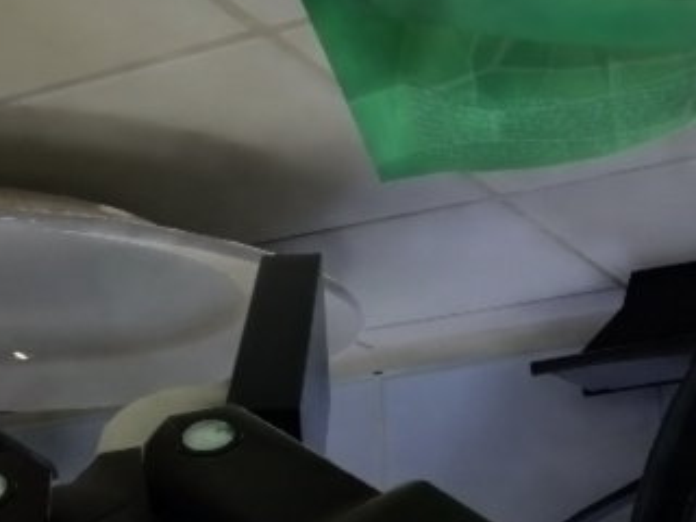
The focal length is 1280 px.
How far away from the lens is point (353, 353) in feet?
1.66

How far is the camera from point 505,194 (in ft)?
1.08

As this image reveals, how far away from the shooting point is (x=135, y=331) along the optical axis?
0.41 meters

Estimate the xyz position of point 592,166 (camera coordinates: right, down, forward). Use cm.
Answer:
(6.0, -2.3, 31.0)

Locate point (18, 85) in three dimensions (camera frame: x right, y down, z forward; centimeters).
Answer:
(-6.4, -3.5, 25.8)

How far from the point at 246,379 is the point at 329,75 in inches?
5.43

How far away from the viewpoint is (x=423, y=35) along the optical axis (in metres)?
0.17

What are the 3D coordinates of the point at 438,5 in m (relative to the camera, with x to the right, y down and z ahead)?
(0.012, -0.034, 0.168)

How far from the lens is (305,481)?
0.352 feet

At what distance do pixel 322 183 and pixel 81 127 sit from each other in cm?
6.4

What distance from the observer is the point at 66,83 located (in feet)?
0.85

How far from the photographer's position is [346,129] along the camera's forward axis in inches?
11.16

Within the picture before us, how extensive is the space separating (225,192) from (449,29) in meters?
0.16

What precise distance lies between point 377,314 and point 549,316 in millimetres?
64

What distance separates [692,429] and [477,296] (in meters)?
0.09

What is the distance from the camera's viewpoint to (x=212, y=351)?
1.346ft

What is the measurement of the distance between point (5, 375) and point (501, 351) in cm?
17.6

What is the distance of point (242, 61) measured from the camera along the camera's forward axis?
0.817 feet
